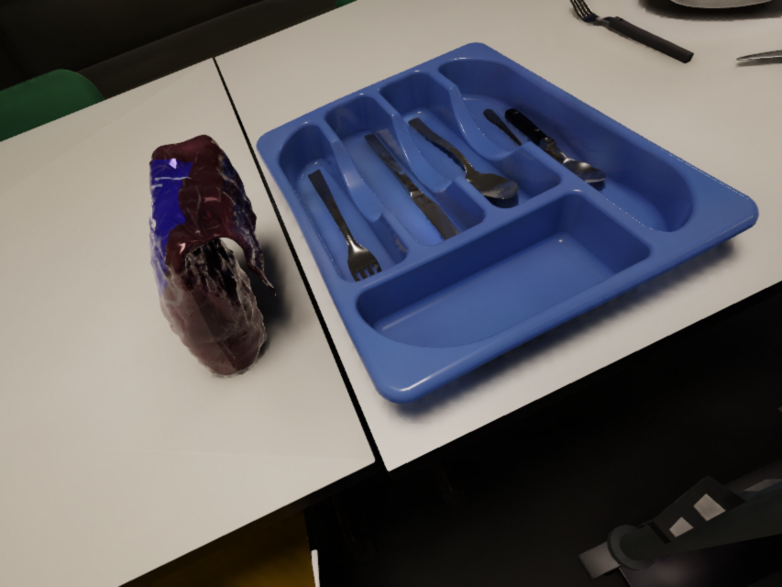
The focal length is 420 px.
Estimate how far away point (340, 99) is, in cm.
46.5
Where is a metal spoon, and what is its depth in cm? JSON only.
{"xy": [483, 184], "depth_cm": 40.7}
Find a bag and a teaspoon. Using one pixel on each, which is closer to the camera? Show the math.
Bag: at (230, 339), depth ≈ 31.4 cm
Teaspoon: at (551, 146), depth ≈ 41.1 cm
Comparison: 31.4 < 41.1
Closer to the camera: bag
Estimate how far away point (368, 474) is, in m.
0.293
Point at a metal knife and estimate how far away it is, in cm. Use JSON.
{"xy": [421, 201], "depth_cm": 40.7}
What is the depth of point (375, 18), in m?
0.691
